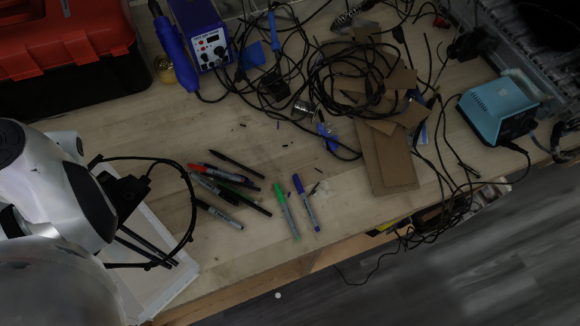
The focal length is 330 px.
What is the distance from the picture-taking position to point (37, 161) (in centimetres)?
34.7

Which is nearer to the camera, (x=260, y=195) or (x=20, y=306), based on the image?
(x=20, y=306)

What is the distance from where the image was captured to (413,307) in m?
1.508

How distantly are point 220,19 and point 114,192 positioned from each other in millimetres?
481

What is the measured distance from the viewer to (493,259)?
1.606 meters

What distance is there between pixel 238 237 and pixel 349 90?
0.434m

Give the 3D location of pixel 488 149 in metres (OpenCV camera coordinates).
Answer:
(0.478, -0.032, 0.800)

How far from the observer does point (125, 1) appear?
0.739 meters

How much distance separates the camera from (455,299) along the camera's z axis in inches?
60.10

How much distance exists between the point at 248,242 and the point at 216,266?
7.9 centimetres

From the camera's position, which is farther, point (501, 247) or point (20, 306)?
point (501, 247)

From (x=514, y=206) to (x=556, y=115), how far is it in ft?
3.684

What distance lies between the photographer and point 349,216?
0.722m

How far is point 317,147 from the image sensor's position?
79.4 centimetres

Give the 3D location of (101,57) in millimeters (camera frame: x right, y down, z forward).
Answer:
(-393, -220, 695)

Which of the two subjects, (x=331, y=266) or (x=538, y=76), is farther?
(x=331, y=266)

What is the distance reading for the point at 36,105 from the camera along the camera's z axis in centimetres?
76.4
